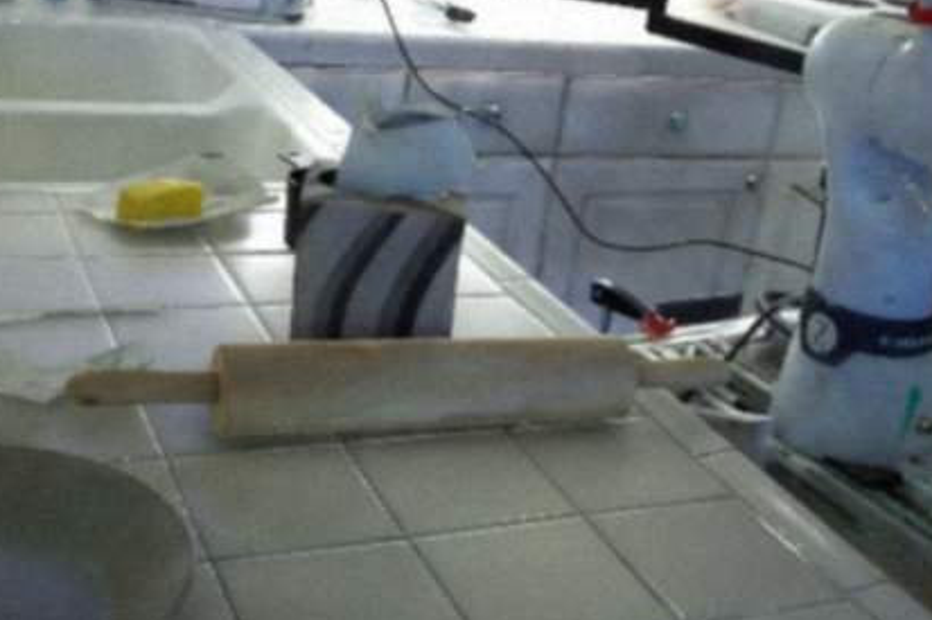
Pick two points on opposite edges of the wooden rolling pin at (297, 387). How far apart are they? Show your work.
Actual size ≈ 44.5 cm
Opposite edges: (63, 395), (730, 373)
Size in pixels = √((730 - 63)² + (395 - 373)²) = 667 px
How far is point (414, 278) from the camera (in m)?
0.891
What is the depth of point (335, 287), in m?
0.891
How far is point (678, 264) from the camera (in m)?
2.595
